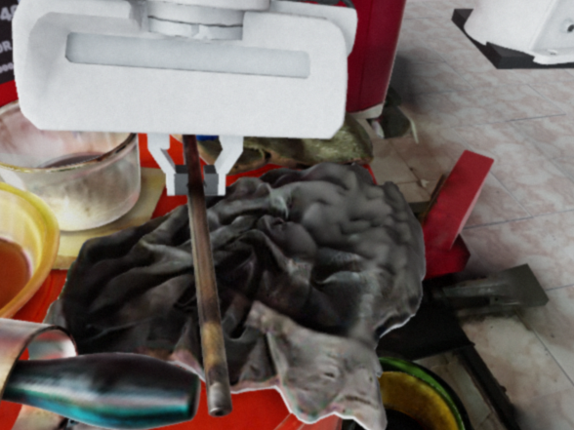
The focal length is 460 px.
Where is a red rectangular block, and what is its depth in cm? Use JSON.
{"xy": [454, 201], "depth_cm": 144.9}
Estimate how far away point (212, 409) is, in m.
0.235
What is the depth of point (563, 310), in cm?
145.5
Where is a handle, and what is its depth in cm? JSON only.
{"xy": [119, 393], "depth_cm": 17.3}
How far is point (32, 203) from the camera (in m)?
0.316
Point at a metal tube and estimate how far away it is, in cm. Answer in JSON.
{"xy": [195, 213], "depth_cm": 31.9}
